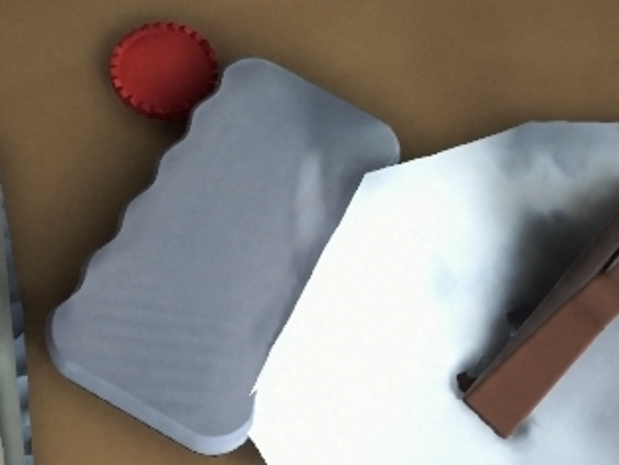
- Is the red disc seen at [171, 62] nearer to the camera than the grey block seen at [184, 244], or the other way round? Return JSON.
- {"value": "grey block"}
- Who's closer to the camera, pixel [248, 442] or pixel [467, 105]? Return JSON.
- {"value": "pixel [248, 442]"}
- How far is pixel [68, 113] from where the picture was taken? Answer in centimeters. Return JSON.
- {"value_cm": 27.9}
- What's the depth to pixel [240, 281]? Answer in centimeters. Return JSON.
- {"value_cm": 24.6}
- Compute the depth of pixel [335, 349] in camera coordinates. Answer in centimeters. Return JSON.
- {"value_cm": 24.6}
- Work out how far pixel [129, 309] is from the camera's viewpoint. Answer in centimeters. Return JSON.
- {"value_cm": 23.9}
